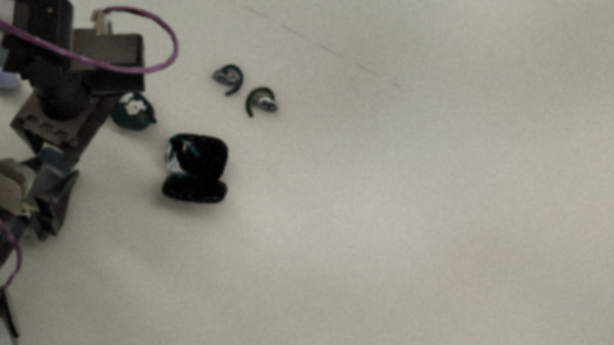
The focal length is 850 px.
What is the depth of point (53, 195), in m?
1.01
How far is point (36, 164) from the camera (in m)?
1.08
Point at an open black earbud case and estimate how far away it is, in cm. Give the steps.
Pixel: (196, 183)
Edges: (194, 203), (196, 134)
Size in pixels = √((196 - 194)² + (203 - 134)²) = 69 px
Real size ≈ 9.1 cm
Depth = focal length × real size / size in pixels = 850 × 9.1 / 69 = 112.1 cm
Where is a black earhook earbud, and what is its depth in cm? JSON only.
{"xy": [263, 104], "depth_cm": 114.4}
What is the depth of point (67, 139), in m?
0.98
